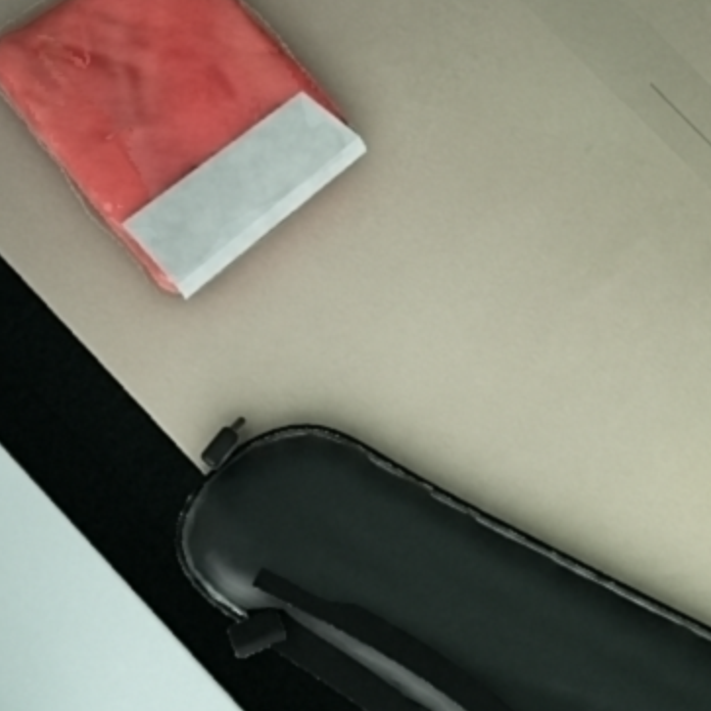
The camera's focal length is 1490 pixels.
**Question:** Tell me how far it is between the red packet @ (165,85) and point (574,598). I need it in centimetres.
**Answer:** 40.4

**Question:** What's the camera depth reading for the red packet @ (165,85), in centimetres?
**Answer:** 93.7

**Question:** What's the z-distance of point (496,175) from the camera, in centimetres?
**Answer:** 96.6

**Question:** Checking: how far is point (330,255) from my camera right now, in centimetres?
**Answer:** 95.1

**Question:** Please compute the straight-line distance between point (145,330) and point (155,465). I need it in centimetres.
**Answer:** 79.4

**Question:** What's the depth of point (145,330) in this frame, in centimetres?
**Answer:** 93.7

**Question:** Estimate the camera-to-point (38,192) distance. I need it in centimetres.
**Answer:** 95.5

